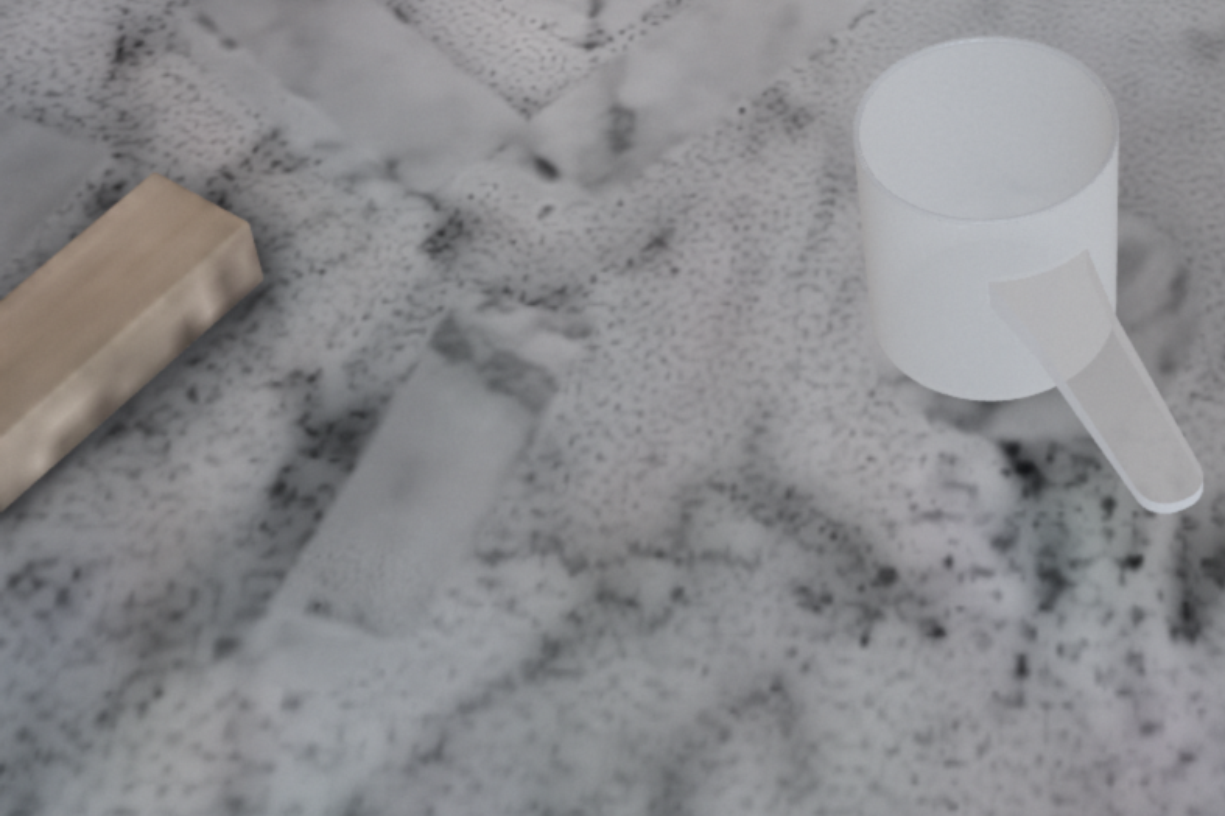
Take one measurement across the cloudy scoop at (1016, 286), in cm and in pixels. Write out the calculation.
Actual size ≈ 4.6 cm
Edges: (871, 321), (1117, 263)
Apparent size = √((1117 - 871)² + (321 - 263)²) = 253 px
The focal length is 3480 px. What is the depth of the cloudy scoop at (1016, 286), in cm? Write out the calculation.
Distance = focal length × actual size / apparent size = 3480 × 4.6 / 253 = 63.3 cm
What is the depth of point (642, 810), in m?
0.569
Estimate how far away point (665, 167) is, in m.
0.670
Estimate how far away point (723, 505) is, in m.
0.612
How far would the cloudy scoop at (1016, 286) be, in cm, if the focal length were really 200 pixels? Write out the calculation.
Distance = focal length × actual size / apparent size = 200 × 4.6 / 253 = 3.6 cm
